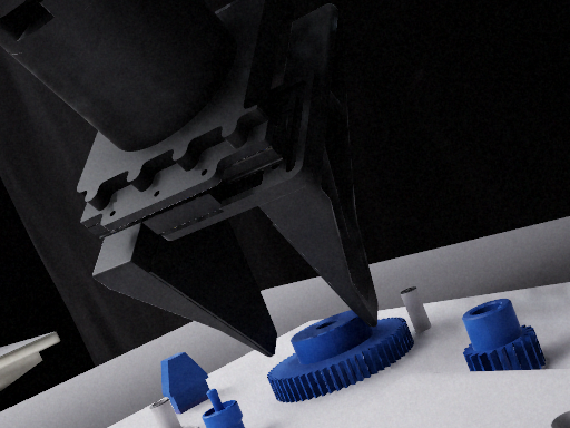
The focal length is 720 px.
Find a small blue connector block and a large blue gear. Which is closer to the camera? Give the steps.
Small blue connector block: pixel (178, 387), depth ≈ 33.9 cm
Large blue gear: pixel (331, 356), depth ≈ 28.4 cm
Comparison: 28.4 < 33.9
Answer: large blue gear
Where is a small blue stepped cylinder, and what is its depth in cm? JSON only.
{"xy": [226, 414], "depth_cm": 24.6}
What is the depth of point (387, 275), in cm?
56.7
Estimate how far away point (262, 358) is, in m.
0.398
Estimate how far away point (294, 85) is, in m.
0.246
